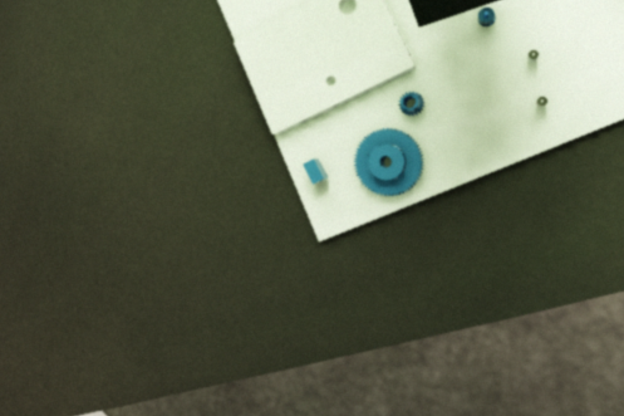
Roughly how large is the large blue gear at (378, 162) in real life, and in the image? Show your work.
Actual span: about 6.1 cm
Endpoints: (354, 162), (422, 162)
Span in pixels = 422 - 354 = 68 px
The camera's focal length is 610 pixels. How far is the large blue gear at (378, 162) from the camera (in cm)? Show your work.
Depth = focal length * actual span / span in pixels = 610 * 6.1 / 68 = 54.7 cm
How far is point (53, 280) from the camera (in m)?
0.718
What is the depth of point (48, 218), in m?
0.727
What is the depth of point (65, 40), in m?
0.734
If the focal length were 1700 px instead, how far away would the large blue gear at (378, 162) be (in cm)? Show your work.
Depth = focal length * actual span / span in pixels = 1700 * 6.1 / 68 = 152.5 cm
